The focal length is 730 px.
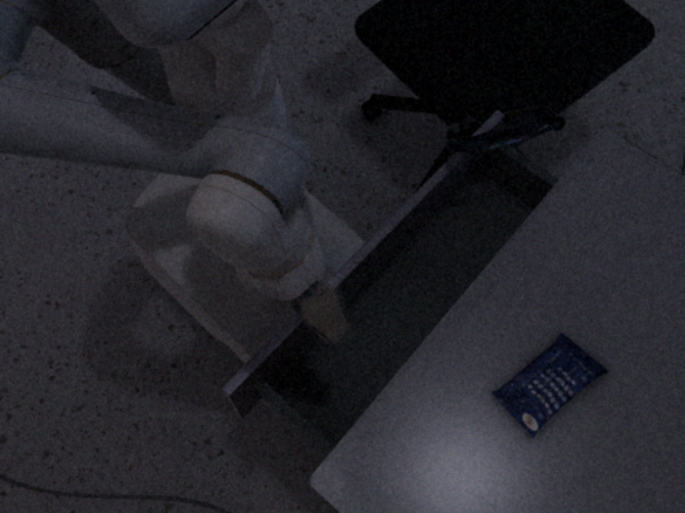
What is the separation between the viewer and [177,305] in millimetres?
1843

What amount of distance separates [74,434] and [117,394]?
13.3 centimetres

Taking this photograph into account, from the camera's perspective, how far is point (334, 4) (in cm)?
215.7

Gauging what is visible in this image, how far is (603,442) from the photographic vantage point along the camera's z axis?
2.806 ft

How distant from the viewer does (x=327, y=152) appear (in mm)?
1979

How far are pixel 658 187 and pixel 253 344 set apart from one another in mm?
852

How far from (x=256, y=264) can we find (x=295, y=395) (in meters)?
0.523

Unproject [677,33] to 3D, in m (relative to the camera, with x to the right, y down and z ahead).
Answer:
(0.923, -0.616, 2.059)

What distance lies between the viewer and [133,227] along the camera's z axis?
63.23 inches

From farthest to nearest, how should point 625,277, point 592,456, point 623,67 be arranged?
point 623,67, point 625,277, point 592,456

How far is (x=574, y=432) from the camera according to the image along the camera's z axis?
0.860m

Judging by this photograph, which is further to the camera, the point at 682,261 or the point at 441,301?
the point at 441,301

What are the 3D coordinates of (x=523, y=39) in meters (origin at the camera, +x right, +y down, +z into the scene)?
(0.366, -0.440, 1.494)

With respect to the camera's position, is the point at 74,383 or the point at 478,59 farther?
the point at 74,383

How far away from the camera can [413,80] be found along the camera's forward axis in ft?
4.883

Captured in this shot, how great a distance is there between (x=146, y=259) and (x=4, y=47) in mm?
948

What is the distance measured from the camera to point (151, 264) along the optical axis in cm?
164.1

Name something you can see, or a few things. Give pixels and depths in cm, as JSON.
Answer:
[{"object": "chair", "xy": [520, 52], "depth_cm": 148.3}, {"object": "snack bar", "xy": [575, 368], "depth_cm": 87.1}]
